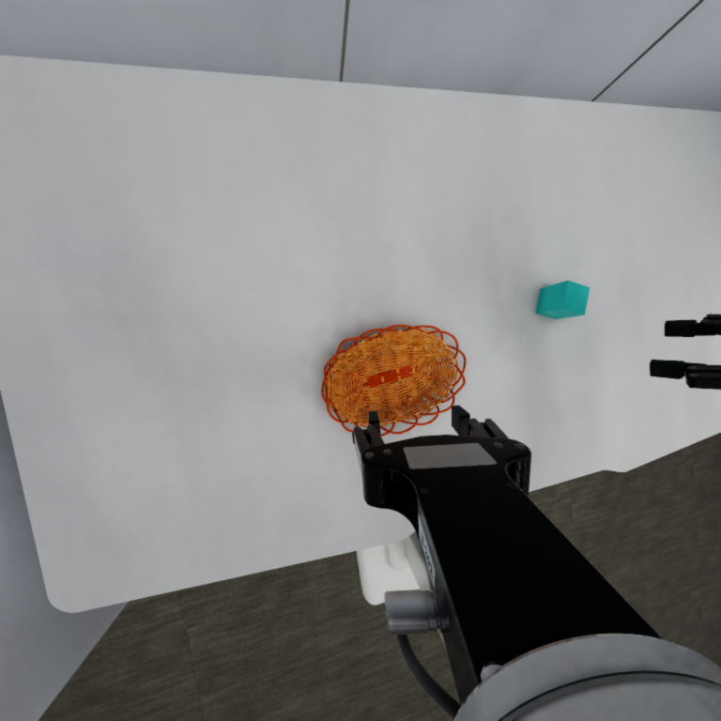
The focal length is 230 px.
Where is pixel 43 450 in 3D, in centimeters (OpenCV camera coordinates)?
(-33.4, 9.4, 23.9)

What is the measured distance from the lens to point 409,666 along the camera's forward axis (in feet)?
0.213

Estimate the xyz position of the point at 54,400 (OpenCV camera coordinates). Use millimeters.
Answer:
(-323, 42, 239)

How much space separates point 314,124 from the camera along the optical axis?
0.280 meters

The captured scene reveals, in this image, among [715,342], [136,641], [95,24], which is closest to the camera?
[95,24]

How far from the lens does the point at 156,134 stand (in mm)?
249

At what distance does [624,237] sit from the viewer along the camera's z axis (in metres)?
0.377

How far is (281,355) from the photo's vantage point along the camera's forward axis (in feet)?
0.921

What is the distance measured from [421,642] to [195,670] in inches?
40.63

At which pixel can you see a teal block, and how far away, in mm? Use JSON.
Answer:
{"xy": [570, 300], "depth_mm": 312}

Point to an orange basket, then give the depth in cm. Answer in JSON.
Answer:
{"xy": [375, 388], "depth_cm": 29.8}

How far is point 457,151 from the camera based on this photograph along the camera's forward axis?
12.47 inches

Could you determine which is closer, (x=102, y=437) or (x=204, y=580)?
(x=102, y=437)

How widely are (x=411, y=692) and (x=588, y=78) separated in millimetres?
2260

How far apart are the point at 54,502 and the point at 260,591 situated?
115.8 cm

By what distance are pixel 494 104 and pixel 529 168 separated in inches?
4.00

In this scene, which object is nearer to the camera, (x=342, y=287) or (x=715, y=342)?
(x=342, y=287)

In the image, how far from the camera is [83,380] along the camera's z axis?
0.244 m

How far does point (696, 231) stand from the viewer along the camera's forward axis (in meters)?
0.407
